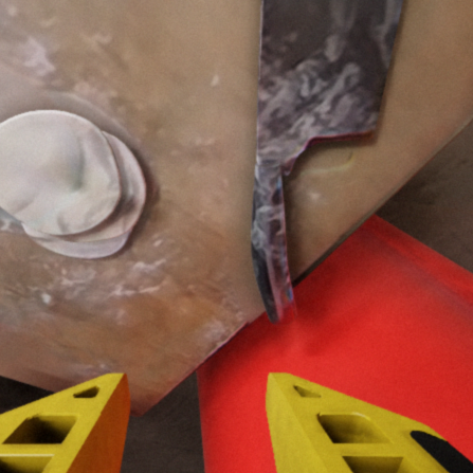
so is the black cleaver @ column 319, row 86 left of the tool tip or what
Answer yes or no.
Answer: no
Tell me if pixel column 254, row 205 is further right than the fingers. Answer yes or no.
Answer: yes
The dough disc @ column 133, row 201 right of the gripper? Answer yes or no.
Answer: no
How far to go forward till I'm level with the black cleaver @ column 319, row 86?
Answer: 12.5 centimetres
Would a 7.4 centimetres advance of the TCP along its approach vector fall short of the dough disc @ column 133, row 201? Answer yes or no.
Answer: yes
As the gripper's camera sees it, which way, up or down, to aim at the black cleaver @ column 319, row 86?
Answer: up
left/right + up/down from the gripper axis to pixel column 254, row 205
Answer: right: 3.3 centimetres / up: 1.3 centimetres
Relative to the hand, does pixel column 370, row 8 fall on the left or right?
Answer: right
